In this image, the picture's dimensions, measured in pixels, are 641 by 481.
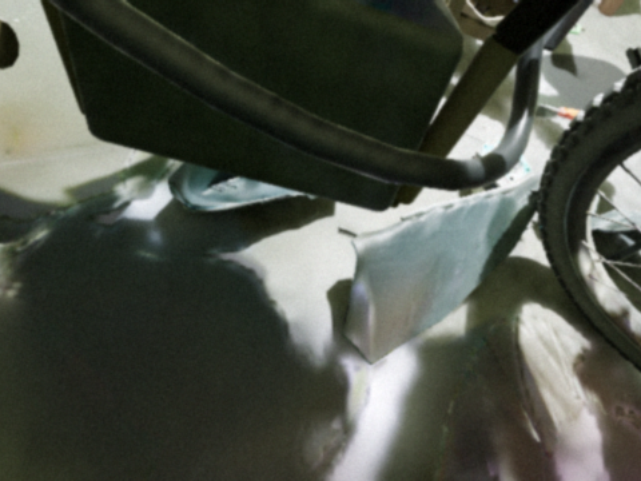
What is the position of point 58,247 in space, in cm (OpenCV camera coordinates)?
(-41.4, 1.2, 64.0)

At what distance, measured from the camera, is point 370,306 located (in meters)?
0.630

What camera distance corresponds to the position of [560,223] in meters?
0.653

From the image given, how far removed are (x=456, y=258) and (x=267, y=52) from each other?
1.708 feet

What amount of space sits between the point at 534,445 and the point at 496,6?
109.1 cm

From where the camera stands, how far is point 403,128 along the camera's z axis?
1.112ft

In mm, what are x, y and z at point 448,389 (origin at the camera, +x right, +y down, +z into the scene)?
(224, 260, 637)

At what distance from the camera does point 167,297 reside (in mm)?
632

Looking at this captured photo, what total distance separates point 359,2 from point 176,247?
51.8 cm

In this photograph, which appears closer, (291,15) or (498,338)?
(291,15)

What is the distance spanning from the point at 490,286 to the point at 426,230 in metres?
0.221

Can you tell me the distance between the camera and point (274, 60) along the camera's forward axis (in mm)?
312

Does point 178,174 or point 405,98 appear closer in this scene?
point 405,98

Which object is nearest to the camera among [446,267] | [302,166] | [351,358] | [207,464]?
[302,166]

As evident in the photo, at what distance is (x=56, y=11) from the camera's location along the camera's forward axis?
364 mm

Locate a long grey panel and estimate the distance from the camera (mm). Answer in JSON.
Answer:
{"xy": [418, 291], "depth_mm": 668}

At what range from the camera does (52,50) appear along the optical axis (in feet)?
2.712

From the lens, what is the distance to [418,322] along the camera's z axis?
2.193 ft

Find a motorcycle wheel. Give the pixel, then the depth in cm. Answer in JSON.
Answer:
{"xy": [577, 165], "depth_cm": 54.8}
